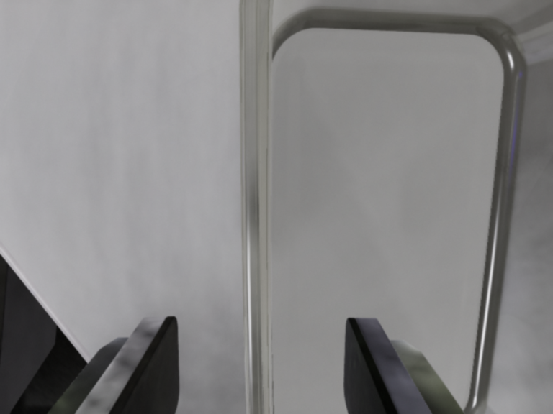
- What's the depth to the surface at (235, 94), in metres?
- I'd estimate 0.111 metres.
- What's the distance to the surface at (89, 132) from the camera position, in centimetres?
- 10.5 centimetres.
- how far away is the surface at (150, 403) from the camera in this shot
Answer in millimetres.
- It's 65 millimetres away.
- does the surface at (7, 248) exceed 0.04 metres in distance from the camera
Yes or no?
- Yes.
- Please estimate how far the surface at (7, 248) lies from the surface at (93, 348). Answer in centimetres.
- It comes to 3.9 centimetres.
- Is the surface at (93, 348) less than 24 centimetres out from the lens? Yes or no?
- Yes.
